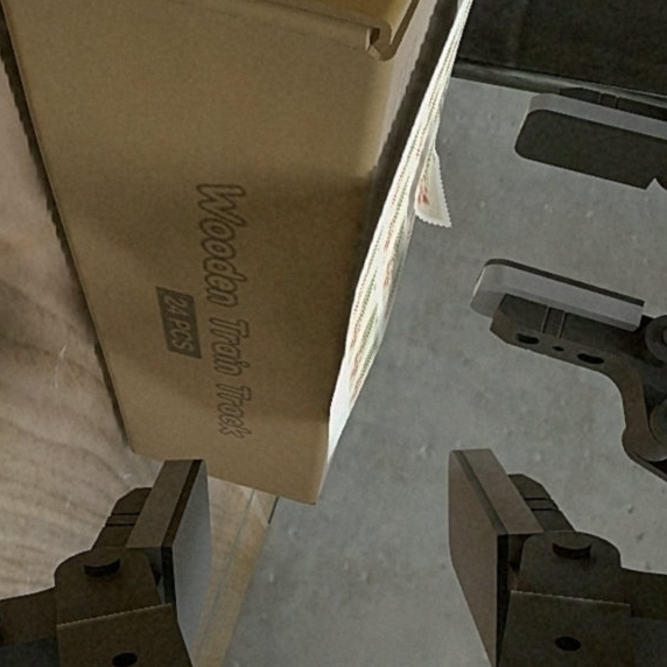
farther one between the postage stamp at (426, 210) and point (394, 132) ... postage stamp at (426, 210)
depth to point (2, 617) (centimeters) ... 11.1
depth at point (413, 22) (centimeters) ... 14.3
